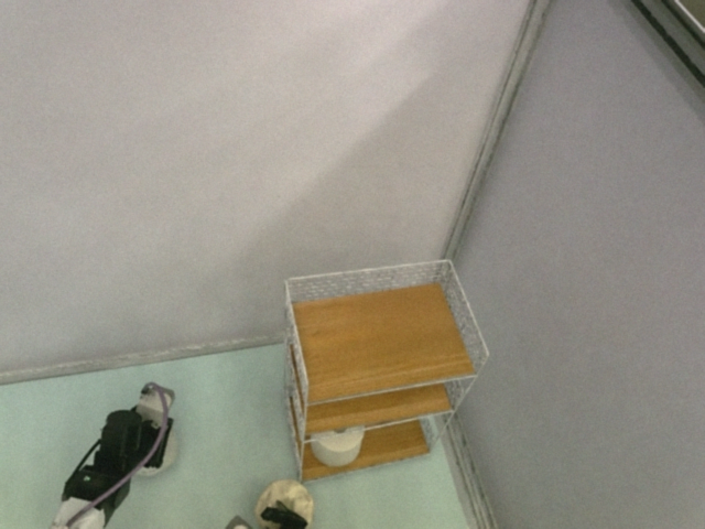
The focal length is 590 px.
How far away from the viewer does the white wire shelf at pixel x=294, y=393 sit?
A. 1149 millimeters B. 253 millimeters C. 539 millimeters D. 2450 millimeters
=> A. 1149 millimeters
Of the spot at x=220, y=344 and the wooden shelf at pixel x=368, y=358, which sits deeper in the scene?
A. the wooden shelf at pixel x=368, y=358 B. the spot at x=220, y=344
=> B. the spot at x=220, y=344
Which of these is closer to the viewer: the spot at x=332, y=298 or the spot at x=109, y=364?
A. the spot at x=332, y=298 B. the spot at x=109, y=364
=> A. the spot at x=332, y=298
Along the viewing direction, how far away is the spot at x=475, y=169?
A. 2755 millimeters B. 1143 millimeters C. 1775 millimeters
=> B. 1143 millimeters
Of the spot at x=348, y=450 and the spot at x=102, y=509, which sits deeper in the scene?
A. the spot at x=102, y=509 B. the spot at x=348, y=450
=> B. the spot at x=348, y=450
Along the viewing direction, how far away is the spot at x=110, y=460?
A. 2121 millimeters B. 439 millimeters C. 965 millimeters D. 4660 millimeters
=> C. 965 millimeters
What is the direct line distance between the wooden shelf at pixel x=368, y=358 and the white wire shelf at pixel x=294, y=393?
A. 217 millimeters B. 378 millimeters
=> A. 217 millimeters
